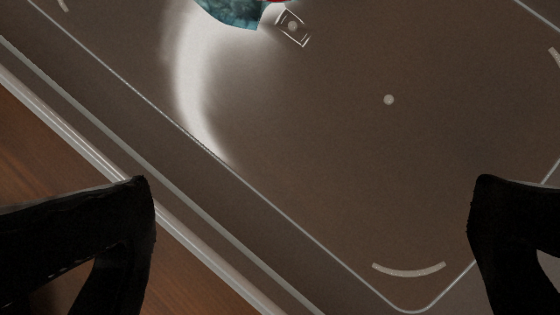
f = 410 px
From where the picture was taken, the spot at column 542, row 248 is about 6.2 centimeters away.
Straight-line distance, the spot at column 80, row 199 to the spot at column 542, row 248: 6.8 centimeters.
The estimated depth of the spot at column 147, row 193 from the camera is 8.0 centimeters.
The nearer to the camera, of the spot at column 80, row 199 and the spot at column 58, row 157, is the spot at column 80, row 199.
